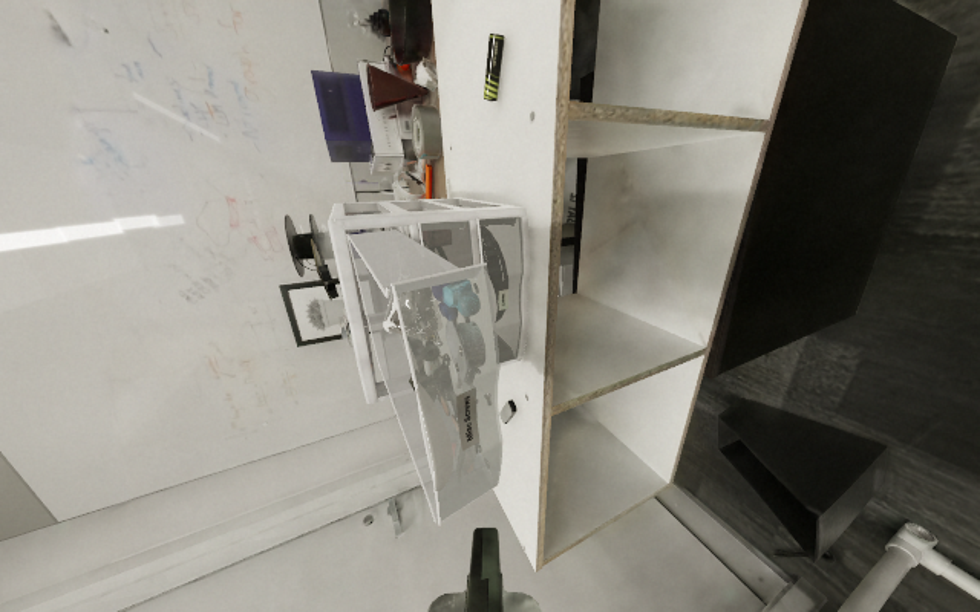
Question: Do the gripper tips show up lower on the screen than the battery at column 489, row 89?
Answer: yes

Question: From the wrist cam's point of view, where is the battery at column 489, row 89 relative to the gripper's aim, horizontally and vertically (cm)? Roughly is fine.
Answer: 0 cm right, 32 cm up

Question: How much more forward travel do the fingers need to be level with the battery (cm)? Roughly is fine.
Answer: ~16 cm

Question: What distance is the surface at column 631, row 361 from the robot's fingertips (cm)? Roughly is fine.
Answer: ~36 cm

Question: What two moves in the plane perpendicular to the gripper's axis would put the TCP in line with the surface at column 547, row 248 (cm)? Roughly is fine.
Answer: 5 cm right, 16 cm up

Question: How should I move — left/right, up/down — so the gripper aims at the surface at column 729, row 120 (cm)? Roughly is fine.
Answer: 25 cm right, 30 cm up

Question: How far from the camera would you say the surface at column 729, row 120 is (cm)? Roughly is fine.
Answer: ~31 cm

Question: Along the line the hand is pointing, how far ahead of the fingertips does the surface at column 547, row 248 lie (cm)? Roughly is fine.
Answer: ~14 cm

